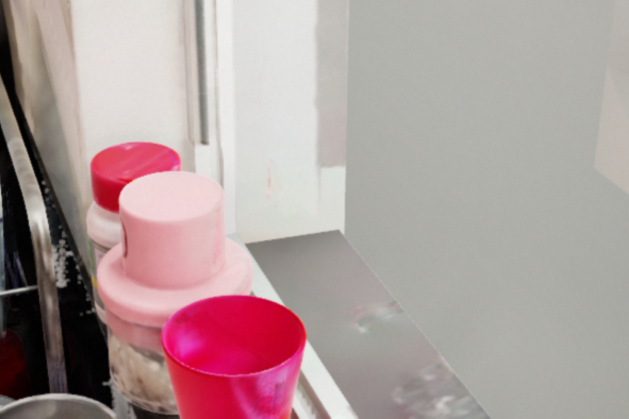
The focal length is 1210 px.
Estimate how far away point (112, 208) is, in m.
0.724
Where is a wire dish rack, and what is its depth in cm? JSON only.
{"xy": [29, 179], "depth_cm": 83.5}
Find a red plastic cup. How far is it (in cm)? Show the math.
Location: (239, 371)
Endpoints: (164, 356), (303, 356)
Span in the image = 303 - 164 = 139 px
Physical span ≈ 6.7 cm
Depth = focal length · physical span / span in the image = 1210 · 6.7 / 139 = 58.3 cm
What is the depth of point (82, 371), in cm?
91.4
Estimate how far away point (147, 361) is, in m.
0.670
